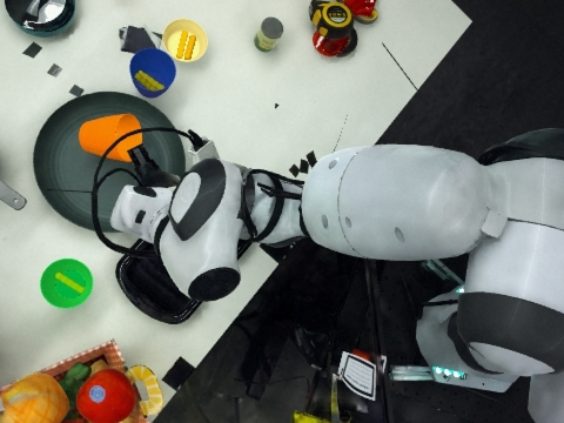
[request] Compute the depth of pixel x=26, y=387 in camera coordinates. A rough figure will do. Tell me briefly.
[reply] Approximately 79 centimetres.
[request] How far away does the green cup at x=62, y=295 sit from the point where this was shot? A rough figure will do. Tell me briefly.
[reply] 96 centimetres, roughly.
[request] Give the depth of the red tomato at x=113, y=385 relative to the camera. A rough figure will do. Tell me briefly.
[reply] 84 centimetres from the camera.
[request] What's the depth to the blue cup at x=150, y=66? A rough figure will do. Tell me briefly.
[reply] Around 104 centimetres.
[request] So how far is the green cup at x=62, y=295 from the blue cup at x=150, y=66? A rough figure will do. Tell me briefly.
[reply] Around 43 centimetres.
[request] For this photo, is pixel x=428, y=88 or pixel x=410, y=71 closer to the camera? Tell me briefly.
[reply] Pixel x=410, y=71 is in front.
[request] Would you say pixel x=146, y=116 sits under 200 centimetres away from the camera? (yes/no)
[reply] Yes
